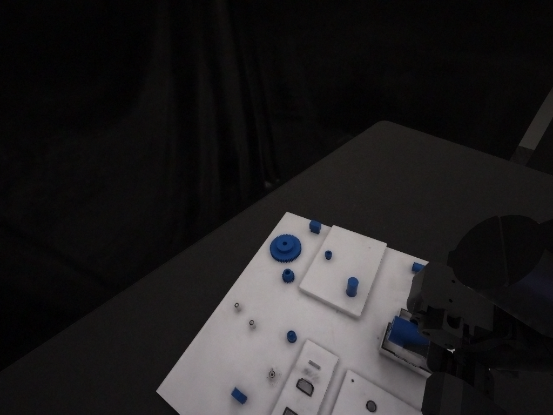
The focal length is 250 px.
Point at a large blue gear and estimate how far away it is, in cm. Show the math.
Location: (289, 247)
Edges: (270, 248), (301, 248)
Size in the image = 301 - 270 = 31 px
Real size ≈ 6.1 cm
Depth = focal length × real size / size in the image = 250 × 6.1 / 31 = 49.2 cm
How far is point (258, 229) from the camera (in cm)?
55.5
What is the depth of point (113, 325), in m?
0.450
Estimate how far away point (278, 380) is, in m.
0.354
